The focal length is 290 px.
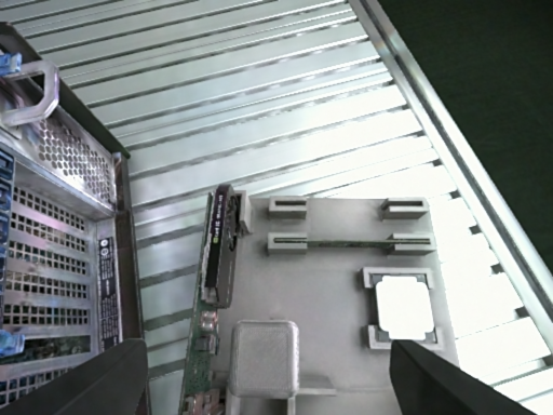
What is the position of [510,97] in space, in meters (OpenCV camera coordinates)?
(1.102, -0.517, 1.356)

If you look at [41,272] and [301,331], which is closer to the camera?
[41,272]

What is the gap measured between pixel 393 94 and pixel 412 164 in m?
0.098

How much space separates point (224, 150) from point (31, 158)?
0.176 m

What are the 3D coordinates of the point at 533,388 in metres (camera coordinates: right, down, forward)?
(0.208, 0.147, 0.234)

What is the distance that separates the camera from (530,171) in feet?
3.973

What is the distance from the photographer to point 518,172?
1.211m

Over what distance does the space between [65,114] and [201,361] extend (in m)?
0.236

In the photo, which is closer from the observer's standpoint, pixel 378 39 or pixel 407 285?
pixel 407 285

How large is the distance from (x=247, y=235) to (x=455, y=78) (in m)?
1.591

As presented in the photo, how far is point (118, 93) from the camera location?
0.371m

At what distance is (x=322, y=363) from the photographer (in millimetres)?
240

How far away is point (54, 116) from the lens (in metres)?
0.234

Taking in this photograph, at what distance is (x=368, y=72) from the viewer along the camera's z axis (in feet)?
1.200

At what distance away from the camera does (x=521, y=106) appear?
4.380 ft

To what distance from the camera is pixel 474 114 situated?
1.330 m

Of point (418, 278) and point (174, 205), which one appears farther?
point (174, 205)
